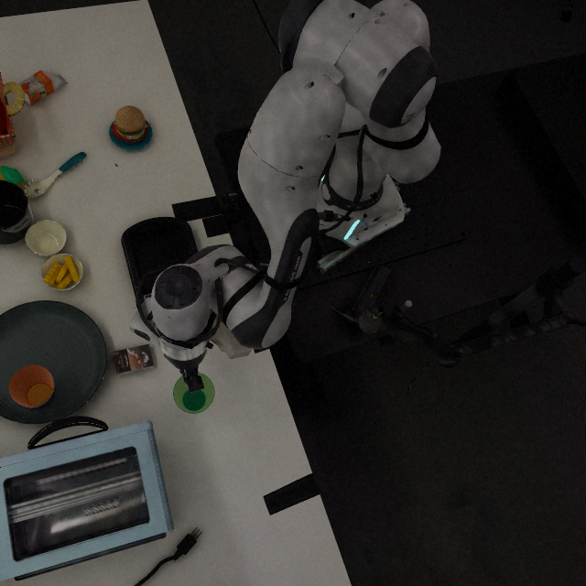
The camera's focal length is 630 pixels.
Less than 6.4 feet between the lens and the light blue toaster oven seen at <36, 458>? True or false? True.
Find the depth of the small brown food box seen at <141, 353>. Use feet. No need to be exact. 4 feet.
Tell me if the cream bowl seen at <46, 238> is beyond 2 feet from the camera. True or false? True.
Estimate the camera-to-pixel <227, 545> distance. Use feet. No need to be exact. 4 feet.
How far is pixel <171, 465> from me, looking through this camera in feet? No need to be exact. 4 feet.
